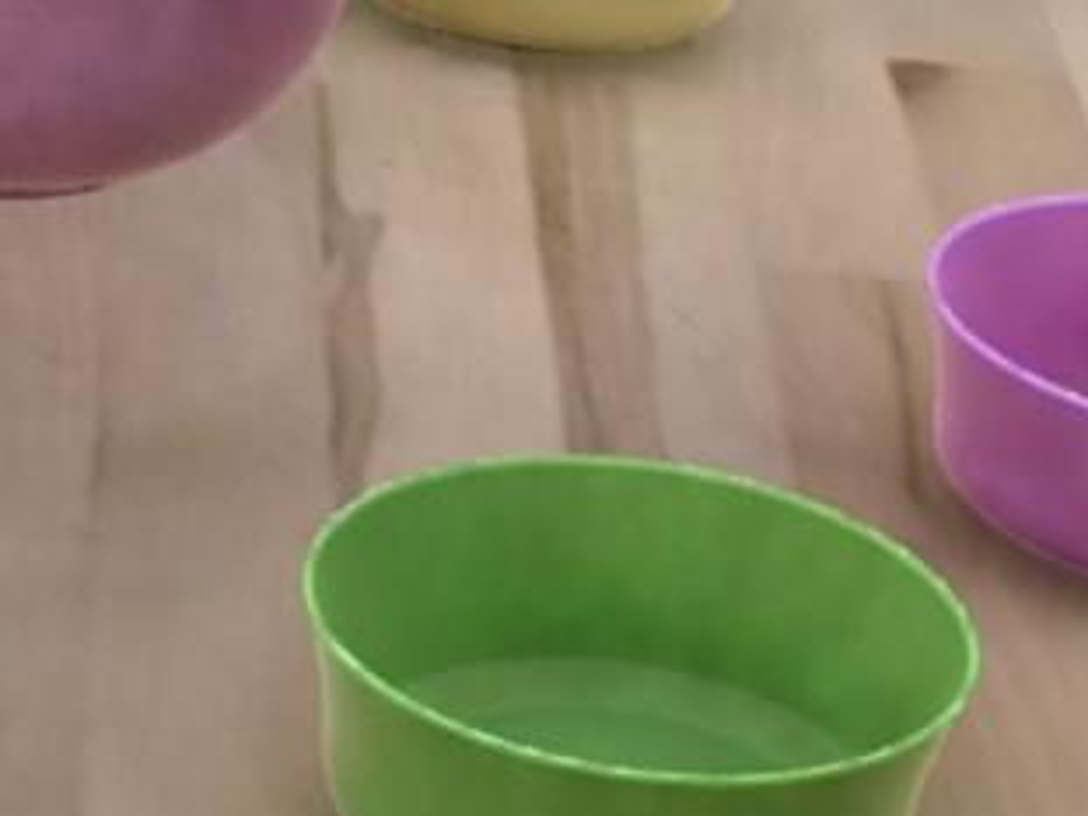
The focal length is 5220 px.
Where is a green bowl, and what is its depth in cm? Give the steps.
Location: (509, 628)
Opposite edges: (318, 661), (937, 750)
Size in pixels = √((937 - 318)² + (750 - 661)²) = 625 px
Real size ≈ 10.5 cm
Depth = focal length × real size / size in pixels = 5220 × 10.5 / 625 = 87.7 cm
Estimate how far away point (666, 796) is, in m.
0.86
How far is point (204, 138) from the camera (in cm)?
97.4
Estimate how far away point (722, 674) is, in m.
0.97
